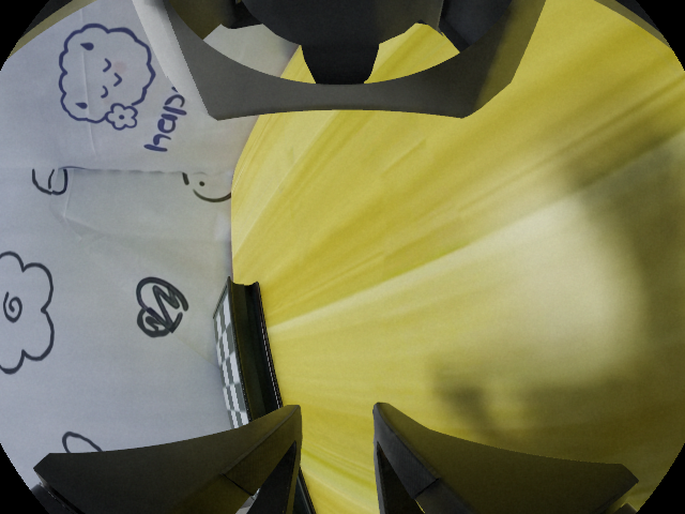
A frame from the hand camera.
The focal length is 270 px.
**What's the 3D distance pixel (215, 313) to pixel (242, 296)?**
120 millimeters

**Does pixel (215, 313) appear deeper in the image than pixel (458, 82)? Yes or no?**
yes

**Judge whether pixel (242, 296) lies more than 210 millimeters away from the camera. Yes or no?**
yes

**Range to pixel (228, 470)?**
28 millimeters

